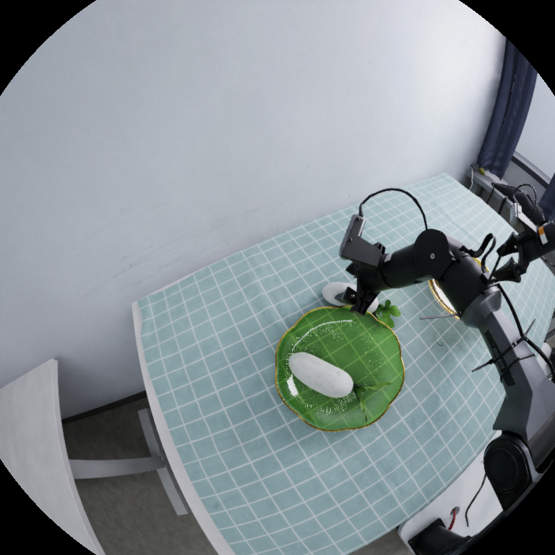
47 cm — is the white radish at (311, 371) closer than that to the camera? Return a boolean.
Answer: True
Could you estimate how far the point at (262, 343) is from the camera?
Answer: 46.3 cm.
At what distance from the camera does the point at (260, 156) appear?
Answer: 45.3 cm.
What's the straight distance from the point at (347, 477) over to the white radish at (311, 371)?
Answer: 22.6 cm.
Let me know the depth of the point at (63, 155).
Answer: 23.4 cm.
